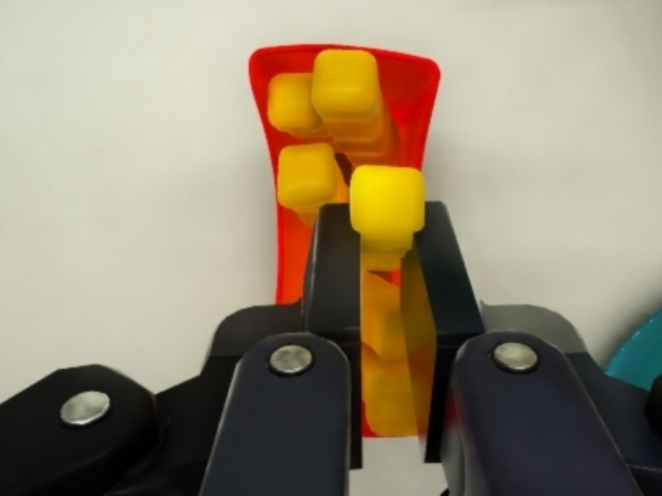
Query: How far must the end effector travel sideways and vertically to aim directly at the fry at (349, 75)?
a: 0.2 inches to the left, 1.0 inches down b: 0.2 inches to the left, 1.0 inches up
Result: b
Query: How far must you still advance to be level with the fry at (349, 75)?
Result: 0.6 inches
